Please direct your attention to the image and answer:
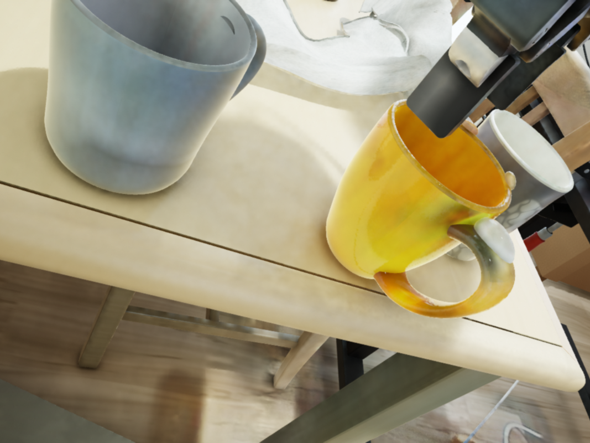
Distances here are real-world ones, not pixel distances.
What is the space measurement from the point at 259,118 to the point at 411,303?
0.588 feet

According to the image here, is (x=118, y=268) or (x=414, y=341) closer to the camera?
(x=118, y=268)

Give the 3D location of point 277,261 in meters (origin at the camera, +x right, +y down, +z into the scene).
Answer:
(-0.010, 0.023, 0.266)

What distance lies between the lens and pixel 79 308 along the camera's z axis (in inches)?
38.47

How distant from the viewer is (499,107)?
0.764 ft

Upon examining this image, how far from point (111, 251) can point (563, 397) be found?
1.847 metres

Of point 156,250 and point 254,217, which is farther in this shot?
point 254,217

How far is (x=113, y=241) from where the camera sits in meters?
0.223

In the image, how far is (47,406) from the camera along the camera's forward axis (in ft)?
2.744

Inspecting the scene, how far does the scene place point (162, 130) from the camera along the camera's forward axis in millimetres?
206

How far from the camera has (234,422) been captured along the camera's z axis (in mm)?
988

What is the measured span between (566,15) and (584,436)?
184.9 cm

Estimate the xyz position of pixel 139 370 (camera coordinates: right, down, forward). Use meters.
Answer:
(-0.326, 0.312, 0.960)

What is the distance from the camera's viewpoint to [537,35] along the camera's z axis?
0.405ft

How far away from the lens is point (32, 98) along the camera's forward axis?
0.250m

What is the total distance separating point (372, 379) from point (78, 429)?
2.084 ft
